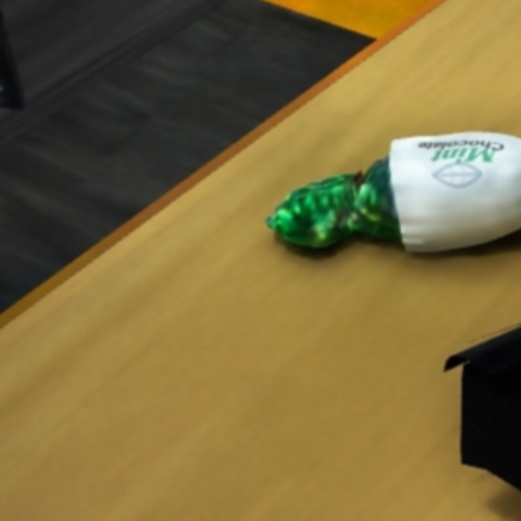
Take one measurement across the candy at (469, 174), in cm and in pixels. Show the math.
Physical size ≈ 1.7 cm
Edge pixels: (466, 133), (475, 245)
Size in the image = √((475 - 466)² + (245 - 133)²) = 112 px
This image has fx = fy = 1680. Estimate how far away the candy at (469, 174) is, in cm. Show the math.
Depth = focal length · physical size / size in the image = 1680 · 1.7 / 112 = 25.5 cm
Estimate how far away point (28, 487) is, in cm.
21.1
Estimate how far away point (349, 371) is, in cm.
22.6
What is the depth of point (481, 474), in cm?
20.2
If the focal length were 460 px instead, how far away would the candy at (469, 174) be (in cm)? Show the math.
Depth = focal length · physical size / size in the image = 460 · 1.7 / 112 = 7.0 cm
